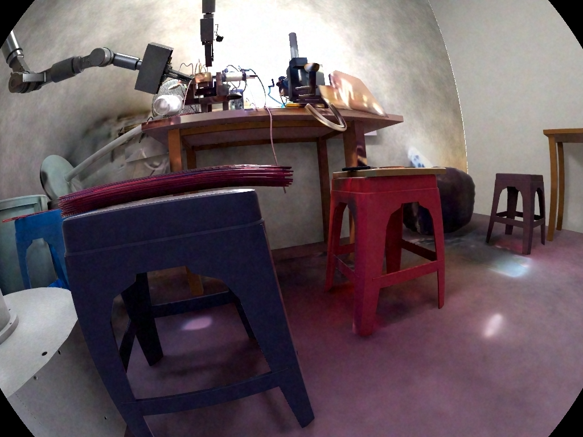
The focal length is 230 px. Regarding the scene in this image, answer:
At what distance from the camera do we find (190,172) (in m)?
0.344

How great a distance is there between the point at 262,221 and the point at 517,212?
1.781 meters

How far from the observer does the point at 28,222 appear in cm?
38.8

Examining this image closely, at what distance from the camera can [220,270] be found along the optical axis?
0.849 feet

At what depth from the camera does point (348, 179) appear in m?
0.651

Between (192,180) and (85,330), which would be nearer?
(85,330)

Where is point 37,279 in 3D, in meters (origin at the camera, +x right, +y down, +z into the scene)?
(-1.071, 0.258, 0.530)

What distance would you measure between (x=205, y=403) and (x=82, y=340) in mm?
233

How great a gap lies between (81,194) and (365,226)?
61.2cm

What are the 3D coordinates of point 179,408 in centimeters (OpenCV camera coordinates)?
(-16.3, 27.7, 23.1)

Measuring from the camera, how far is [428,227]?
1.283 meters

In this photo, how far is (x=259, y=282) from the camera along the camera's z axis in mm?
279

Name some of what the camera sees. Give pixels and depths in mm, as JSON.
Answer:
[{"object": "dark purplish-brown stool", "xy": [537, 183], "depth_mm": 779}, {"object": "pale round disc", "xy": [64, 182], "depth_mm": 900}, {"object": "red plastic stool", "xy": [388, 193], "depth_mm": 563}, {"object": "tan wooden board", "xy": [404, 171], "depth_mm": 544}]

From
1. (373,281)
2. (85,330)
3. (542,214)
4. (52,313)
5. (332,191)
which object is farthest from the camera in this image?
(542,214)

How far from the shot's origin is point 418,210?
1291mm

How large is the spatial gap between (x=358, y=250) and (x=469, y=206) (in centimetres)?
129.9

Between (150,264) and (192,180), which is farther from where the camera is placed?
(192,180)

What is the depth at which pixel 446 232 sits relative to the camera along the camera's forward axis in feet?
4.470
